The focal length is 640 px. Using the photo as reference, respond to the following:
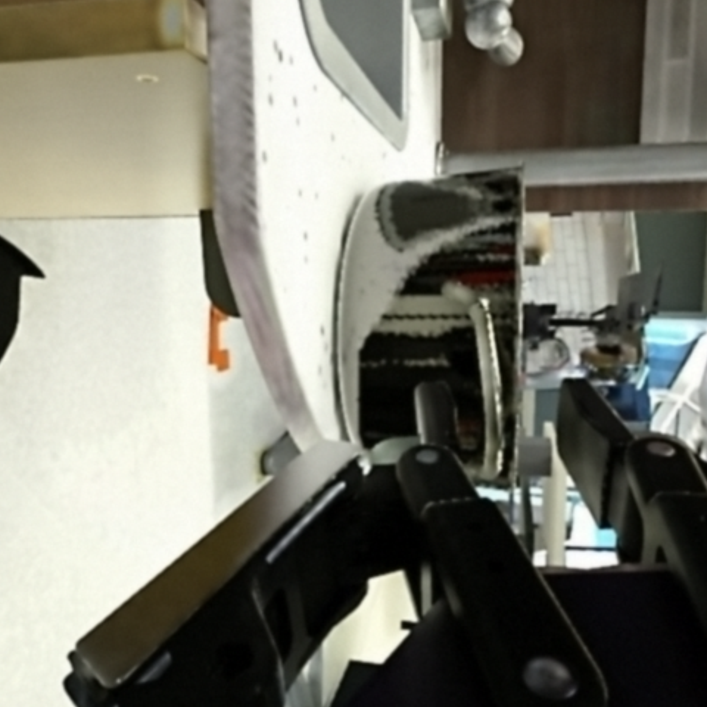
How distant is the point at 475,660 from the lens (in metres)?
0.075

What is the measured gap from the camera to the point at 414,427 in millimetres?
210

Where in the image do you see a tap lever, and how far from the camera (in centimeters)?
(501, 39), 36.2 centimeters

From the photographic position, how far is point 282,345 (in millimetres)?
173

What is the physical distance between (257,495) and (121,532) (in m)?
1.075

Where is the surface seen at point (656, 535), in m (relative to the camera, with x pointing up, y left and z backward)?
(-0.029, -0.048, -0.097)

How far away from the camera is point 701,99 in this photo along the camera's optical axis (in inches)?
17.20

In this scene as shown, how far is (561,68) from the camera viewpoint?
1.569ft

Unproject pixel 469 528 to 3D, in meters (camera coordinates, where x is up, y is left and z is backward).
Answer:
(-0.026, -0.018, -0.094)

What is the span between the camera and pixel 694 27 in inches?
17.03

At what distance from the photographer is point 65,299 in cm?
93.3

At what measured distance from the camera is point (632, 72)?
18.37 inches

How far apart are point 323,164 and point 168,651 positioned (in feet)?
0.501

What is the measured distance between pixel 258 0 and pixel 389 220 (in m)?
0.083
